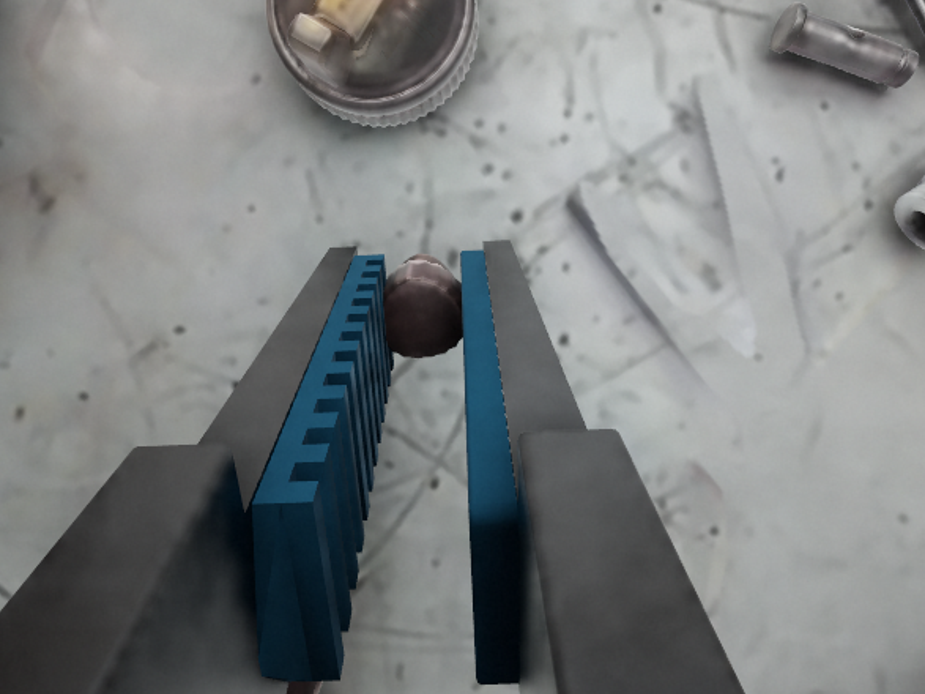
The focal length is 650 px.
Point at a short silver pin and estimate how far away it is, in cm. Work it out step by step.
Position in the image: (839, 43)
Opposite edges: (777, 23), (915, 69)
Size in pixels = sqrt((915 - 777)^2 + (69 - 23)^2) = 145 px
True size ≈ 2.6 cm
Depth = focal length * true size / size in pixels = 650 * 2.6 / 145 = 11.7 cm
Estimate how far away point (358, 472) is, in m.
0.059
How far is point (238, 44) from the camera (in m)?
0.127
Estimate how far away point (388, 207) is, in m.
0.129
